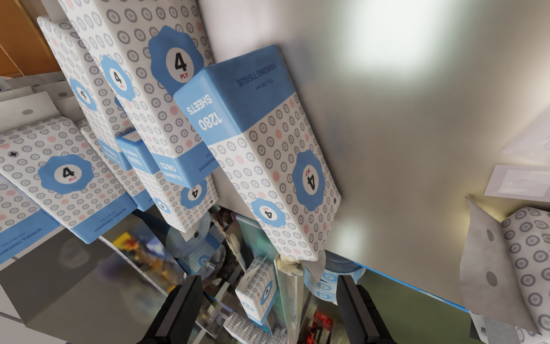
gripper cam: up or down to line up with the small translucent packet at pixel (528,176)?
up
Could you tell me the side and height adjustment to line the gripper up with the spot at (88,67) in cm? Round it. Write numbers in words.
twenty-nine centimetres left, seventeen centimetres up
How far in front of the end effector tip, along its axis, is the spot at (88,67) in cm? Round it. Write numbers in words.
twenty-five centimetres
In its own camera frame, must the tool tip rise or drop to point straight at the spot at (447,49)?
up
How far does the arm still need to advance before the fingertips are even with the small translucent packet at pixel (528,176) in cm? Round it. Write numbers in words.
thirteen centimetres
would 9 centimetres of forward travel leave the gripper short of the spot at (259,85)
yes
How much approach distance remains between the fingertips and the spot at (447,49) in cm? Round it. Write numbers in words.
fourteen centimetres
